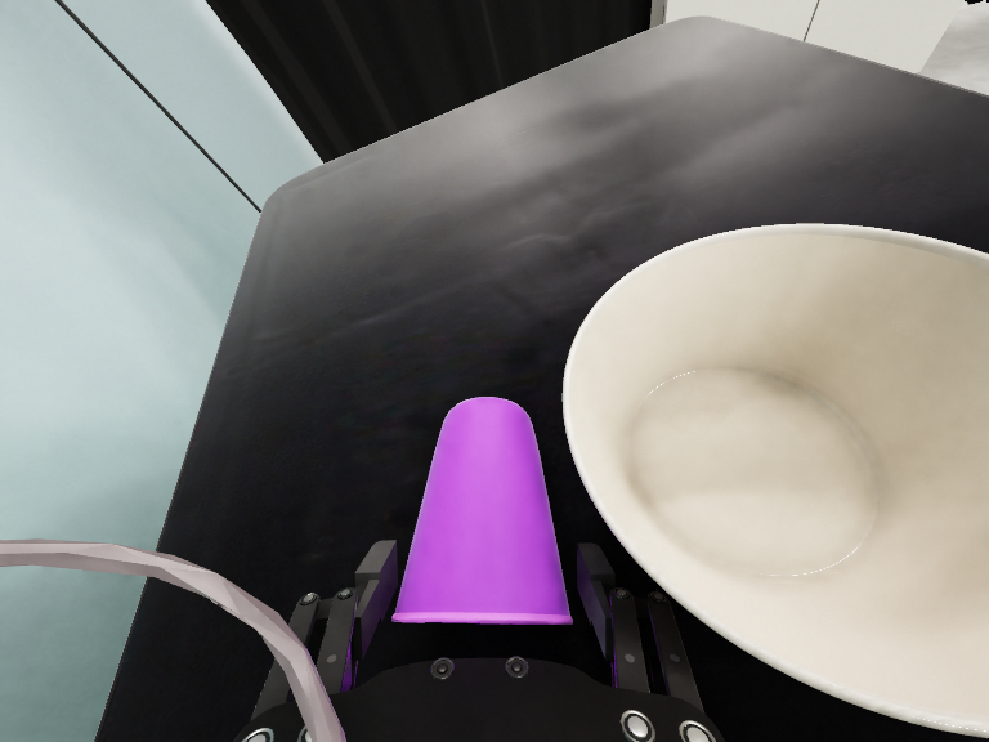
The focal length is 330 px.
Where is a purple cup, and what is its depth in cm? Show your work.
Pixel: (470, 517)
Opposite edges: (482, 623), (485, 396)
Span in the image = √((485 − 482)² + (623 − 396)²) = 227 px
True span ≈ 8.1 cm
Depth = focal length × true span ÷ span in the image = 330 × 8.1 ÷ 227 = 11.8 cm
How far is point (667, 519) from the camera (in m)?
0.14
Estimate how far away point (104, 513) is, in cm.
40.8
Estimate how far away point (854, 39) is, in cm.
107.6
